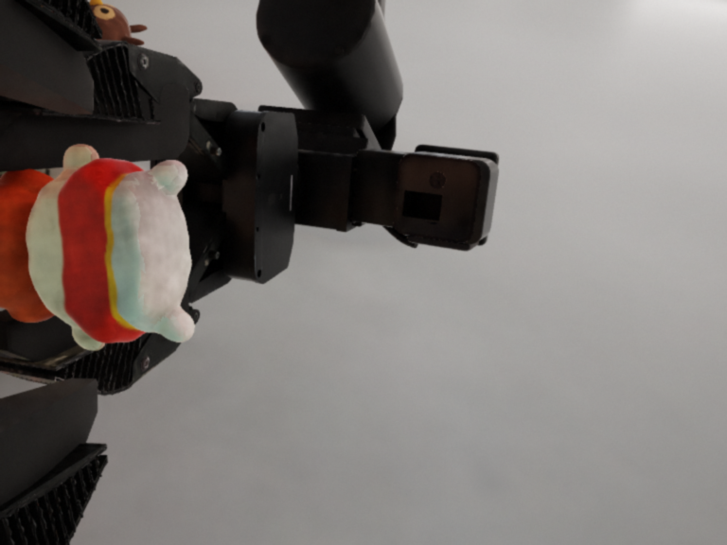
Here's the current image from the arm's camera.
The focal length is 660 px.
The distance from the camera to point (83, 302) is 6.4 inches.
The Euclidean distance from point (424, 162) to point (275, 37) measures 5.4 inches.
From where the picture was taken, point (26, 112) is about 7.3 inches away.
